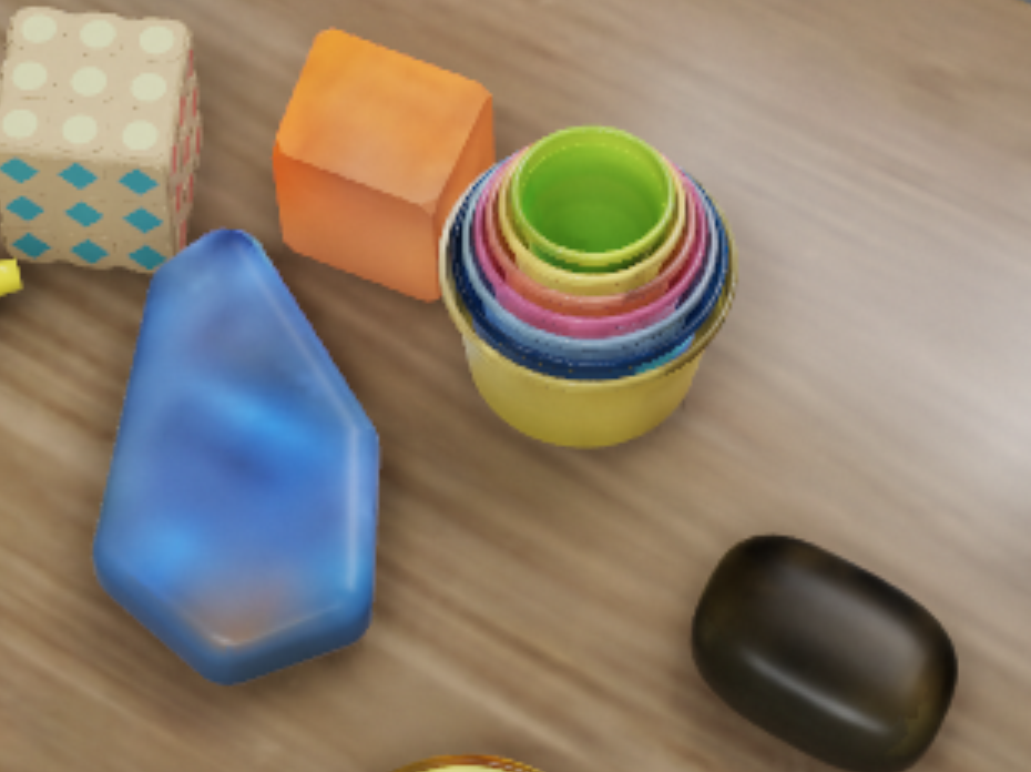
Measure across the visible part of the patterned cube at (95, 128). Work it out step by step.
Actual size: about 8.0 cm
Endpoints: (82, 265), (106, 14)
Apparent size = sqrt((106 - 82)^2 + (265 - 14)^2) = 252 px
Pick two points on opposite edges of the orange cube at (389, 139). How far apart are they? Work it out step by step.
Actual size: about 7.2 cm
Endpoints: (337, 268), (421, 60)
Apparent size = sqrt((421 - 337)^2 + (268 - 60)^2) = 224 px
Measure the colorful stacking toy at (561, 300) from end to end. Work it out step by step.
Actual size: about 8.7 cm
Endpoints: (466, 349), (724, 219)
Apparent size = sqrt((724 - 466)^2 + (349 - 219)^2) = 289 px
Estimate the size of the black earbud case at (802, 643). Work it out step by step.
Actual size: about 7.7 cm
Endpoints: (702, 589), (944, 720)
Apparent size = sqrt((944 - 702)^2 + (720 - 589)^2) = 275 px
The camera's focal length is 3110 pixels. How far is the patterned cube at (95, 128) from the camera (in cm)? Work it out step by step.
Distance = focal length * actual size / apparent size = 3110 * 8.0 / 252 = 98.7 cm
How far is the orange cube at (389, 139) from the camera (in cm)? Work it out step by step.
Distance = focal length * actual size / apparent size = 3110 * 7.2 / 224 = 100.0 cm
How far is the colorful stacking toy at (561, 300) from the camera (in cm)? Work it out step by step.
Distance = focal length * actual size / apparent size = 3110 * 8.7 / 289 = 93.6 cm
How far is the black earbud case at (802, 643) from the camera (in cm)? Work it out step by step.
Distance = focal length * actual size / apparent size = 3110 * 7.7 / 275 = 87.1 cm
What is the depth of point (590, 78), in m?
1.02
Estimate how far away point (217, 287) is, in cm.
94.9
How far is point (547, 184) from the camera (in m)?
0.92
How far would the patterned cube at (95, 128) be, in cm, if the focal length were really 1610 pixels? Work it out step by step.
Distance = focal length * actual size / apparent size = 1610 * 8.0 / 252 = 51.1 cm
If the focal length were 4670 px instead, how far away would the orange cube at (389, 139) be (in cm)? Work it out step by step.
Distance = focal length * actual size / apparent size = 4670 * 7.2 / 224 = 150.1 cm
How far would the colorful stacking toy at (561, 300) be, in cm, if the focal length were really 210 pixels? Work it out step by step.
Distance = focal length * actual size / apparent size = 210 * 8.7 / 289 = 6.3 cm
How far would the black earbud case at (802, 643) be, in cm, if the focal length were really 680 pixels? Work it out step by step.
Distance = focal length * actual size / apparent size = 680 * 7.7 / 275 = 19.0 cm
